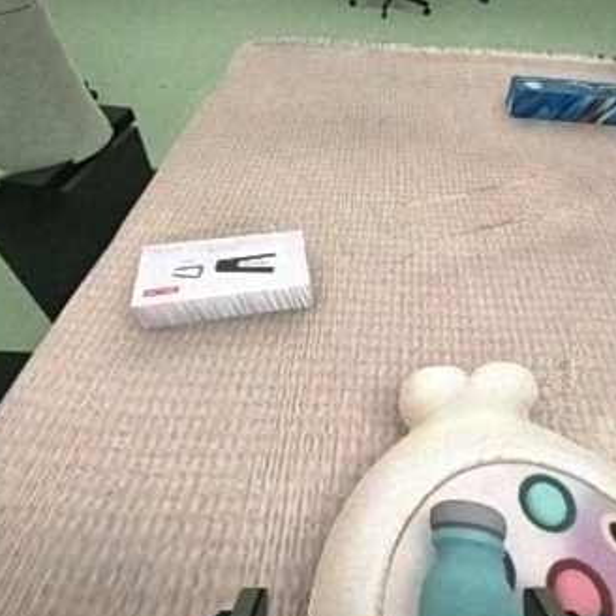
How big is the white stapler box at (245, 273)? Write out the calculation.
Physical span: about 12.5 cm
Edge pixels: (135, 289), (306, 265)
Span in the image = sqrt((306 - 135)^2 + (289 - 265)^2) = 173 px
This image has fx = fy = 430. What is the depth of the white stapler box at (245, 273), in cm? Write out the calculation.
Distance = focal length * physical span / span in the image = 430 * 12.5 / 173 = 31.1 cm
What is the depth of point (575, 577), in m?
0.179
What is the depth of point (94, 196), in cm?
47.9
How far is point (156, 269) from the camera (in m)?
0.328
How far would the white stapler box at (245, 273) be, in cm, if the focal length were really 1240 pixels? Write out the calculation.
Distance = focal length * physical span / span in the image = 1240 * 12.5 / 173 = 89.6 cm
